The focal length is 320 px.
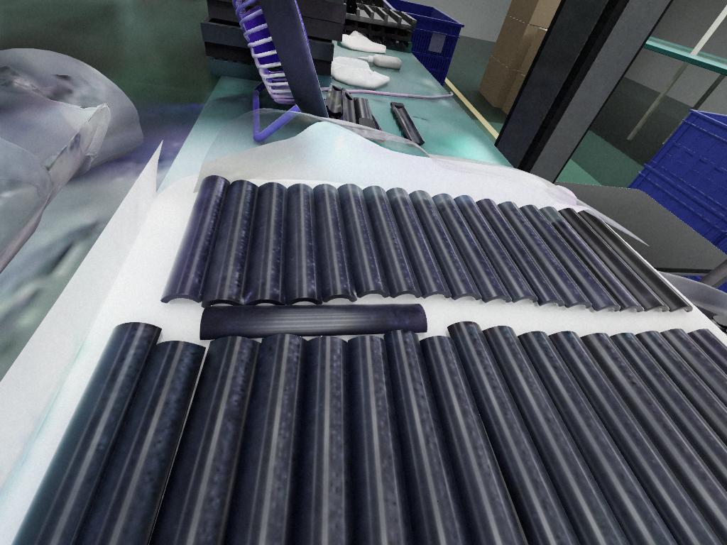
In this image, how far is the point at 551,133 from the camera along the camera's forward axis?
629 mm

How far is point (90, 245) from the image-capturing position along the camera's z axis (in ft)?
0.688

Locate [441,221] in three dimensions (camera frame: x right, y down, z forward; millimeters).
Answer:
(67, -44, 278)

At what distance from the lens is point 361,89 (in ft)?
1.739

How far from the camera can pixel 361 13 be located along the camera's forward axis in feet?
2.536

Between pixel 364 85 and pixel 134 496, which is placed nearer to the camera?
pixel 134 496

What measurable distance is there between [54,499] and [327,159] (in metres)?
0.295

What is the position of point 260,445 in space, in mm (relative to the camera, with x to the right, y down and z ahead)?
(-43, 72, 135)

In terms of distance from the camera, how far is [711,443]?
17.1cm

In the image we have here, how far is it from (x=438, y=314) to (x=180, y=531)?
0.166 m

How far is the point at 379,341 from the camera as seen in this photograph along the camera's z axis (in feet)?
0.595

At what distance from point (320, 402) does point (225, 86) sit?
1.507 feet

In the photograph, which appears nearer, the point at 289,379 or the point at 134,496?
the point at 134,496

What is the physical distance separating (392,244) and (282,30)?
213mm

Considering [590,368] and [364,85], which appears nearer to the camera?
[590,368]

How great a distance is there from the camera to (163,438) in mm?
132

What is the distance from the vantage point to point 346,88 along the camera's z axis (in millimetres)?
523
